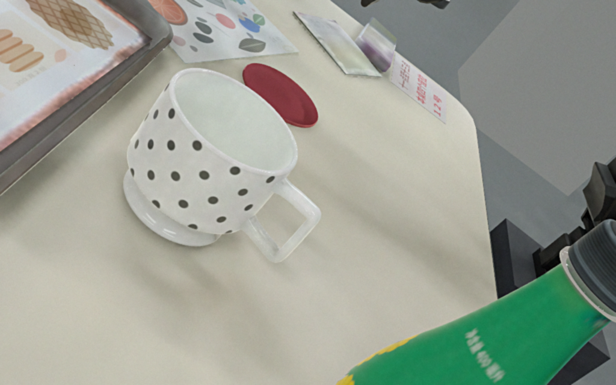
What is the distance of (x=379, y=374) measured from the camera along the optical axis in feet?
0.864

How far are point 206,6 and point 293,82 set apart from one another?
12.2cm

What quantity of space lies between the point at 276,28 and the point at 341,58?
0.099m

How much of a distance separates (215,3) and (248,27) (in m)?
0.044

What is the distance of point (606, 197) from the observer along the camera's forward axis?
0.662 m

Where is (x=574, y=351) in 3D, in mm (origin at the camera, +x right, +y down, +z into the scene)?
(95, 56, 232)

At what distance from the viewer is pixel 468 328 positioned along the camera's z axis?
247mm

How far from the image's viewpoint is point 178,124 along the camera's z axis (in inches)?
14.30

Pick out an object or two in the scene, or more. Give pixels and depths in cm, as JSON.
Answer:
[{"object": "flat silvery packet", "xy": [342, 47], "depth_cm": 84.1}, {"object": "white notice", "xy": [422, 96], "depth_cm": 93.3}, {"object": "purple white packet", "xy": [384, 43], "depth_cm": 94.6}, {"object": "white polka dot mug", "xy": [198, 171], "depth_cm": 36.7}]

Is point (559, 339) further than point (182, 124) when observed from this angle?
No

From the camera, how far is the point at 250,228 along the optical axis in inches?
16.10

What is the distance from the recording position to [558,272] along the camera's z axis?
0.231m

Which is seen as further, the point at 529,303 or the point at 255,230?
the point at 255,230

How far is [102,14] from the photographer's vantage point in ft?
1.780

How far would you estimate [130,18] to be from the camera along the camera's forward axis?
1.861ft

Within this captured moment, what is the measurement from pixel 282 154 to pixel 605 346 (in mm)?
496

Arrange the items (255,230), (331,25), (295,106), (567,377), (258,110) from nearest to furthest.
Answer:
1. (255,230)
2. (258,110)
3. (295,106)
4. (567,377)
5. (331,25)

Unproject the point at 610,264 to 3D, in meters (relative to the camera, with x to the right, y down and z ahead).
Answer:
(0.099, 0.023, 0.213)
